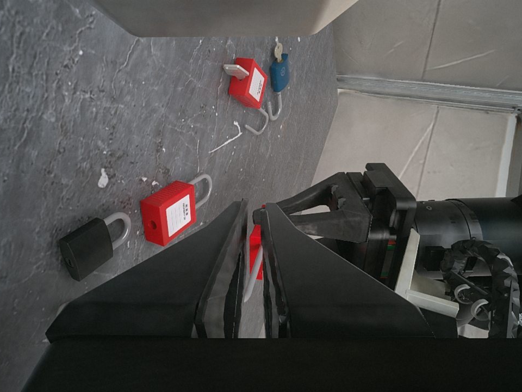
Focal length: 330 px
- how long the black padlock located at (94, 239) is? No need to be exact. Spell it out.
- Five centimetres
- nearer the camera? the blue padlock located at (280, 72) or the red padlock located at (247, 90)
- The red padlock
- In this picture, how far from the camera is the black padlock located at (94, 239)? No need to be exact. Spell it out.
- Twenty-one centimetres
